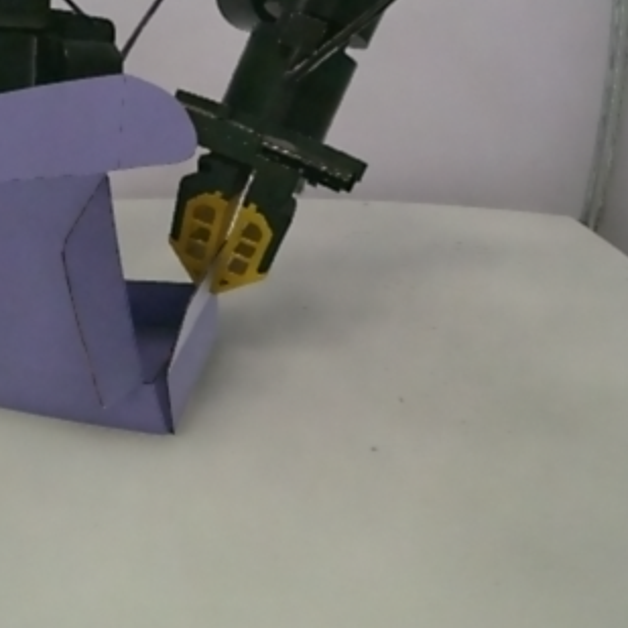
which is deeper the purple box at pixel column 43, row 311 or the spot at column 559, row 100 the spot at column 559, row 100
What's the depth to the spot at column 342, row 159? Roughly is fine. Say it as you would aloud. eight inches
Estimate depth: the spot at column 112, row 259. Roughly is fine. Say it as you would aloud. seven inches
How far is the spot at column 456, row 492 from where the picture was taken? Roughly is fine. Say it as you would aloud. nine inches
